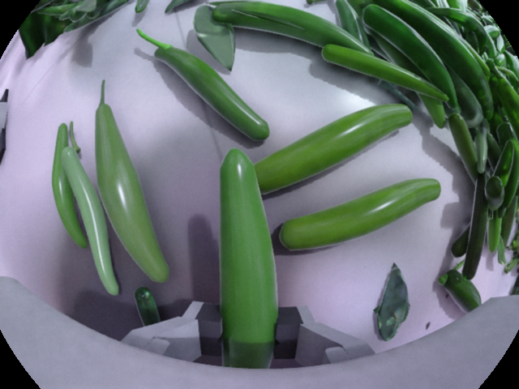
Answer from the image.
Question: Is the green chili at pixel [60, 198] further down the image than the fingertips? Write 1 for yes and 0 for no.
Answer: 0.

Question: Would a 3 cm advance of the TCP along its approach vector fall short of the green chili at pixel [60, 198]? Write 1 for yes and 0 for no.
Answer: 0

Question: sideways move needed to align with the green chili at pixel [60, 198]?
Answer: The TCP must translate sideways to align with the green chili at pixel [60, 198], by 5.7 in to the left.

